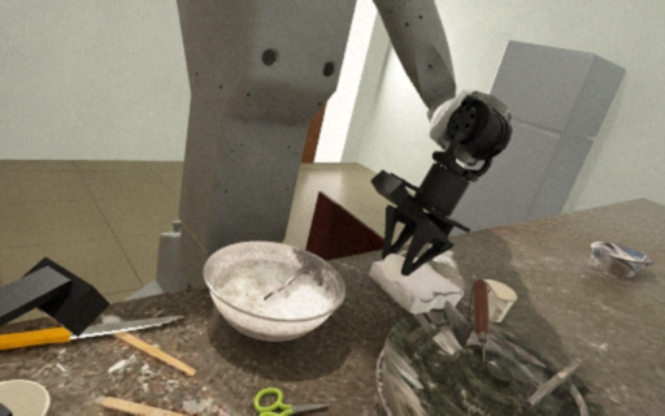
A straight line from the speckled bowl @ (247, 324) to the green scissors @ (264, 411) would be 0.097 metres long.
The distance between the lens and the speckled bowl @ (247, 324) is 0.476 metres.
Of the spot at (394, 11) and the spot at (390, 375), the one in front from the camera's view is the spot at (390, 375).
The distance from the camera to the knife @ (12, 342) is 0.415 metres.
